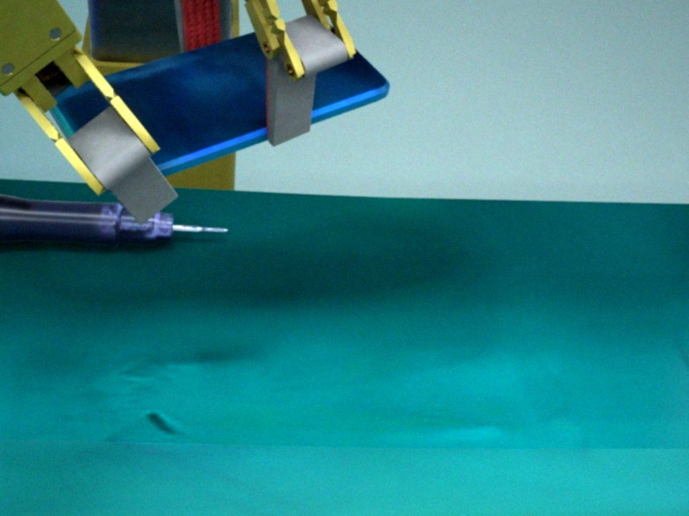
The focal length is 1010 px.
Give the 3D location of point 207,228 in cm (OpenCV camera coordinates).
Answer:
(-10.6, -2.3, 78.2)

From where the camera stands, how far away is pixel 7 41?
15.19 inches

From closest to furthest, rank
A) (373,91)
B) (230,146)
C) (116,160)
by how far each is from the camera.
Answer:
(116,160) → (230,146) → (373,91)

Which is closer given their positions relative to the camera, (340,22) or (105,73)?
(340,22)

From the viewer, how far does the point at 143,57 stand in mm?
906

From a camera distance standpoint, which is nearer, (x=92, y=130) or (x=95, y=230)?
(x=92, y=130)

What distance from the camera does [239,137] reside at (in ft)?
1.672

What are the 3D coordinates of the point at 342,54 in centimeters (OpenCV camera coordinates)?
(-0.1, -9.4, 46.2)

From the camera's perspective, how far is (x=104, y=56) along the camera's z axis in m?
0.902

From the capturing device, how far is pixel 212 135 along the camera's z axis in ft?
1.667

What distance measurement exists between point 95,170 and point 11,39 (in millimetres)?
63

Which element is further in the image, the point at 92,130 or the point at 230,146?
the point at 230,146

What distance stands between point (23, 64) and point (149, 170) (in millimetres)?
86

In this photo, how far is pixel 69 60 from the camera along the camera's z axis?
41.1 centimetres

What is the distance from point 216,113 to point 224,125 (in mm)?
11

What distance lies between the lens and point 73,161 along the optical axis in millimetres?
418

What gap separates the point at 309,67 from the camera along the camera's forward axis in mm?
454

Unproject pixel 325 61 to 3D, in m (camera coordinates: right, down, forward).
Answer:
(-0.008, -0.090, 0.458)

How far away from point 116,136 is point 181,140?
0.258ft

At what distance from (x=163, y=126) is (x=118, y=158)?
0.092m

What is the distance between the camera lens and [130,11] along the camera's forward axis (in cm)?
87.2

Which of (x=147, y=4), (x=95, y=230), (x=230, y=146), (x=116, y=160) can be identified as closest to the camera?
(x=116, y=160)

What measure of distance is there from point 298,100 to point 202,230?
29.9cm
